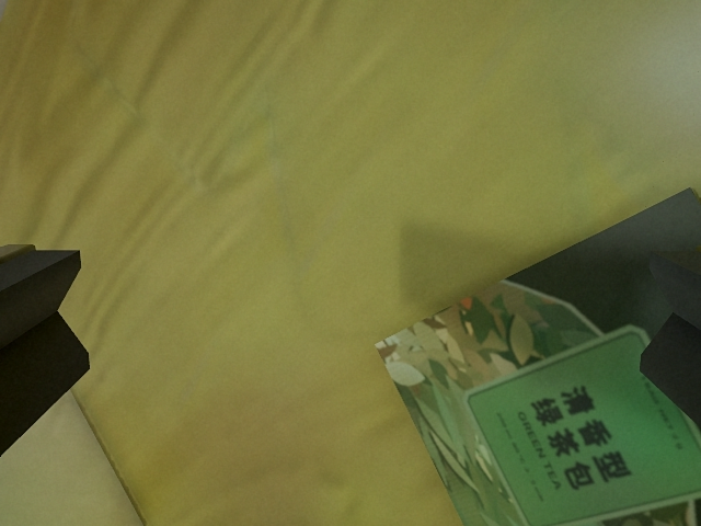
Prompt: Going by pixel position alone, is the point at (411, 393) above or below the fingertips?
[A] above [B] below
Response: B

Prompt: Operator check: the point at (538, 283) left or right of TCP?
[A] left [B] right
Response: B

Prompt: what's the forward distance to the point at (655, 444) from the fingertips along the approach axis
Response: 1.0 cm

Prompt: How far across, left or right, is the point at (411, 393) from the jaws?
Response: 1.3 cm to the right

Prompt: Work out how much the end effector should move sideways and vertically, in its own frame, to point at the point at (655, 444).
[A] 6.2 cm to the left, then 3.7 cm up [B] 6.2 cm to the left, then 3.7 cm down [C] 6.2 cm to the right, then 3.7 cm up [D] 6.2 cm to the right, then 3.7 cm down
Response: D

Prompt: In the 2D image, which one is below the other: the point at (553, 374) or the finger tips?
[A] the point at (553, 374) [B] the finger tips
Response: A

